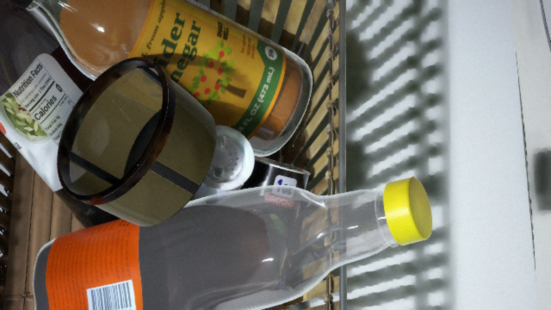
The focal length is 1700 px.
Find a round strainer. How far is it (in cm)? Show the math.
Pixel: (144, 114)
Endpoints: (105, 210), (171, 78)
Span in the image = √((171 − 105)² + (210 − 78)²) = 148 px
Real span ≈ 8.4 cm
Depth = focal length × real span / span in the image = 1700 × 8.4 / 148 = 96.5 cm
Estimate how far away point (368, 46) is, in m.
1.127
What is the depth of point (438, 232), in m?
1.082
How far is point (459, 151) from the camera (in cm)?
110.0
